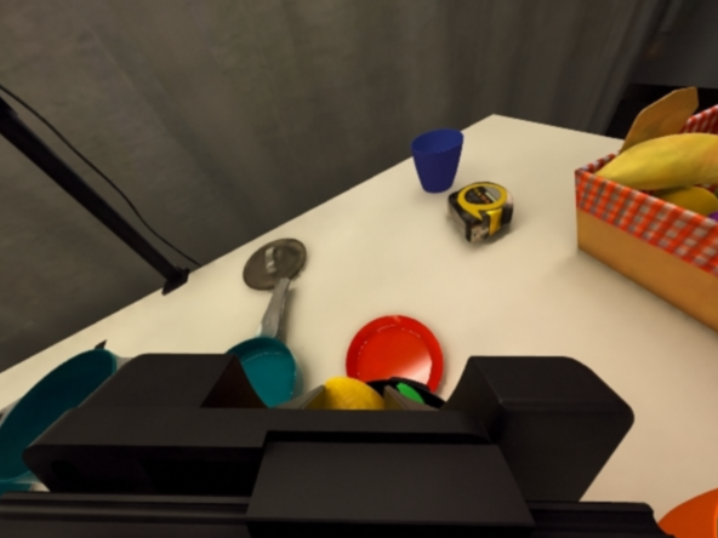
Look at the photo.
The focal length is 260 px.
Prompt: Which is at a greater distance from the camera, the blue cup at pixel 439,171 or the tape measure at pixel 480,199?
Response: the blue cup

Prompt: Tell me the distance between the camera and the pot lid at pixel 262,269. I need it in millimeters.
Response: 402 millimetres

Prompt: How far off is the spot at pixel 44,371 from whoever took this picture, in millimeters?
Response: 382 millimetres

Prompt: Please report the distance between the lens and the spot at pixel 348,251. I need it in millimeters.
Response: 398 millimetres

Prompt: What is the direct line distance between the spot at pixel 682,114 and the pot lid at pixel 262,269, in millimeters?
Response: 497 millimetres

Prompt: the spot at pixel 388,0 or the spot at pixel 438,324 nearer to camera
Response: the spot at pixel 438,324

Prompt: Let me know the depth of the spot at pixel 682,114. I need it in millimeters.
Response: 244 millimetres

